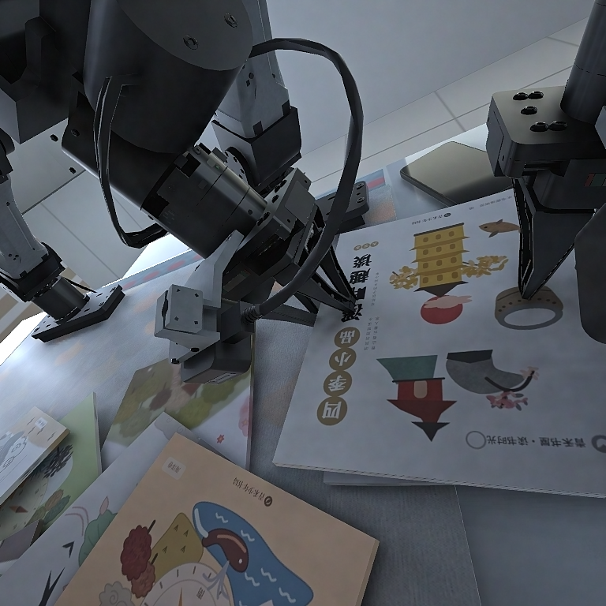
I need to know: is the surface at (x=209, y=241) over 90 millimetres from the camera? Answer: Yes.
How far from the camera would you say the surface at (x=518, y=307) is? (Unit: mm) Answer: 202
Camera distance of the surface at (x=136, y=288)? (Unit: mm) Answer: 632
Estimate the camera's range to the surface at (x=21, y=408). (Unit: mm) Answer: 498
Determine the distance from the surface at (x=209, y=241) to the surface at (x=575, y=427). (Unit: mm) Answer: 206
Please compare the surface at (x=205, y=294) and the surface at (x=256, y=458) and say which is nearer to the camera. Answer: surface at (x=205, y=294)
